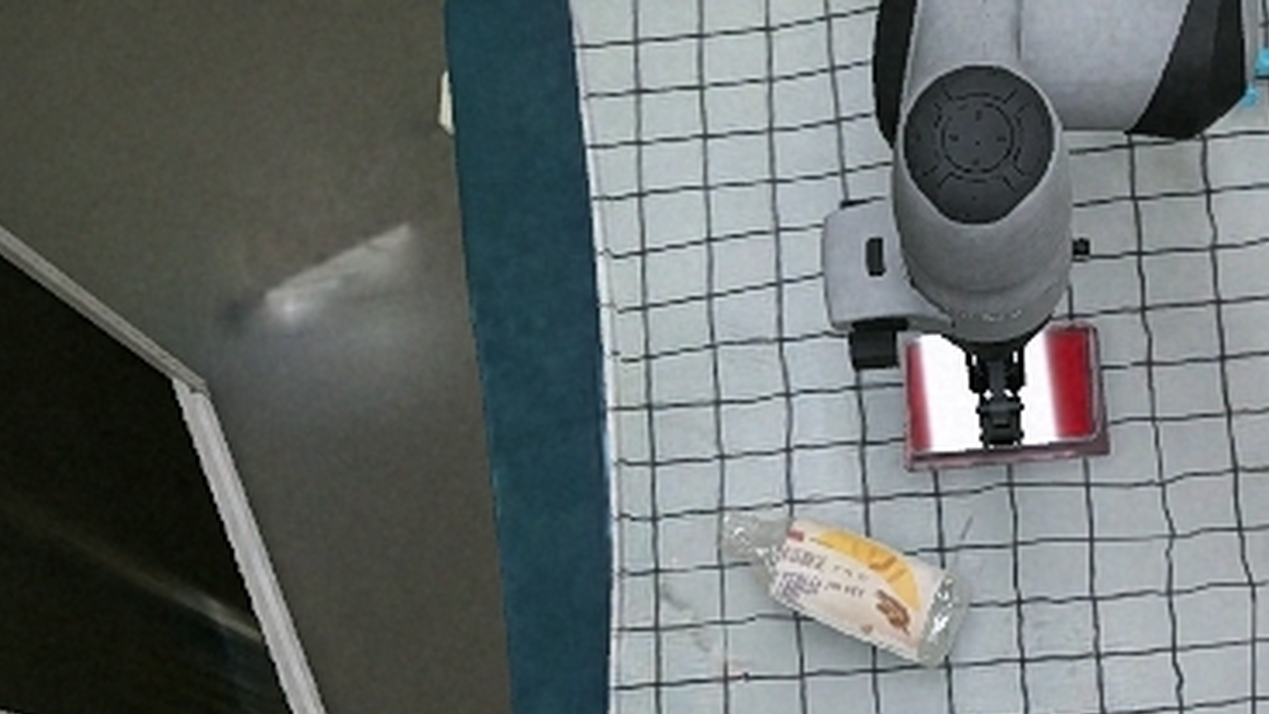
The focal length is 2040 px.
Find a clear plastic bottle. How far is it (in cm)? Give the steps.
Pixel: (867, 581)
Edge pixels: (717, 526), (958, 627)
Size in the image = sqrt((958 - 717)^2 + (627 - 526)^2) = 261 px
Real size ≈ 16.9 cm
Depth = focal length * real size / size in the image = 2040 * 16.9 / 261 = 132.1 cm
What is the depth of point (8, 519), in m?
1.457
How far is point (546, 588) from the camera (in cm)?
136.3
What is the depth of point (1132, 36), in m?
0.961
